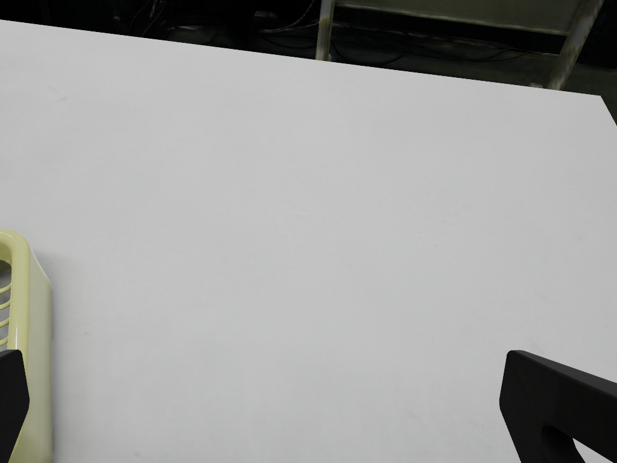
how much sideways and how much vertical for the gripper to target the spot at pixel (470, 434)
(Unit: centimeters) Roughly is fine. Reply in plain English. 9 cm to the right and 9 cm down, roughly.
How far is the fingertip position from the spot at pixel (494, 376) in centimeters? Roughly is fine. Reply in plain English. Close to 16 cm.
Estimate the camera's range to the spot at pixel (412, 350). (Unit: centimeters) Roughly is fine. Reply in plain English. Estimated at 23 cm.
Tell me the along-axis distance from the gripper's tips to the spot at pixel (470, 434). (Unit: centimeters) Roughly is fine. Reply in plain English. 8 cm along the approach axis.
In the left-right direction, how far is the spot at pixel (412, 350) from the fingers in centimeters? Roughly is fine. Reply in plain English. It's 7 cm to the right.
